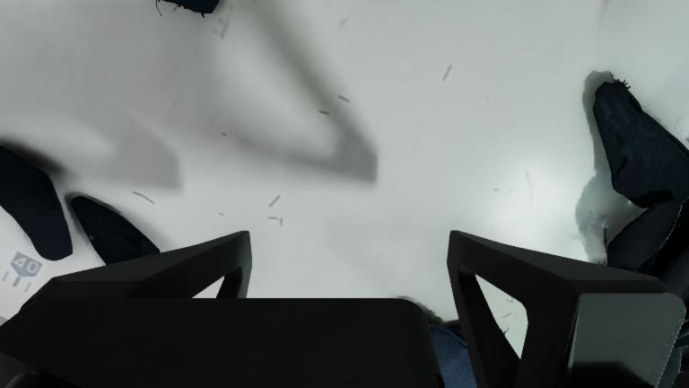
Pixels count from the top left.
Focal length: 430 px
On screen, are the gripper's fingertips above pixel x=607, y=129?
No.
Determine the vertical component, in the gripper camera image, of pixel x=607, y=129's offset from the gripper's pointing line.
The up/down move of the end effector in its own frame that lines it up with pixel x=607, y=129 is 3.6 cm up.
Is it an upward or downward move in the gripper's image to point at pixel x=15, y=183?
For the fingers to point right at pixel x=15, y=183, the wrist-cam view says move up.
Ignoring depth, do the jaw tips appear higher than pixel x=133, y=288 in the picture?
Yes.
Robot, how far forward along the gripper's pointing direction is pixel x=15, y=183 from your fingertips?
The along-axis distance from the fingertips to pixel x=15, y=183 works out to 1.8 cm.
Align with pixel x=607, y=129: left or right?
Relative to the end effector, pixel x=607, y=129 falls on the right.
